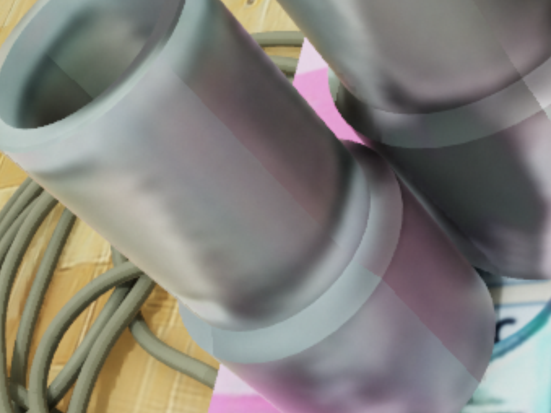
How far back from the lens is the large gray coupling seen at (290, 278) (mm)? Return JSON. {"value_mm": 160}
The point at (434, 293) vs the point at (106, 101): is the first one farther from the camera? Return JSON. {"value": true}
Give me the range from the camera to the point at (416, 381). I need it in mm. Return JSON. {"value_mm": 180}
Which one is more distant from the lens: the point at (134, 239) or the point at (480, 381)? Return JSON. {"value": "point at (480, 381)"}
